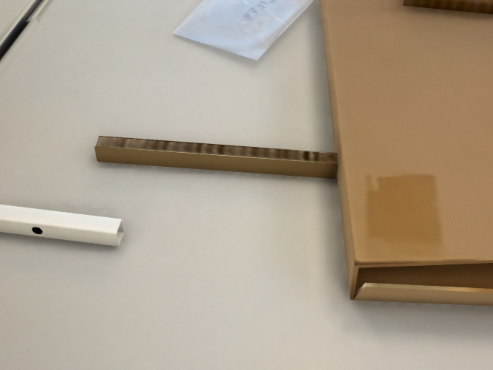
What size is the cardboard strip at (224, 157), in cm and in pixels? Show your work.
True size ~ 20.3 cm
Opposite edges: (94, 148), (337, 166)
Size in the image = sqrt((337 - 94)**2 + (166 - 148)**2) = 244 px
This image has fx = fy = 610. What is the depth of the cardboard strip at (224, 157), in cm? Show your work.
Distance from the camera = focal length * true size / size in the image = 610 * 20.3 / 244 = 50.8 cm
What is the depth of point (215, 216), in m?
0.485
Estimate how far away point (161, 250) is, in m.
0.458
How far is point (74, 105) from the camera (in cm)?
57.5
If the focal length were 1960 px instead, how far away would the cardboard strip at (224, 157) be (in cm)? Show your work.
Distance from the camera = focal length * true size / size in the image = 1960 * 20.3 / 244 = 163.1 cm
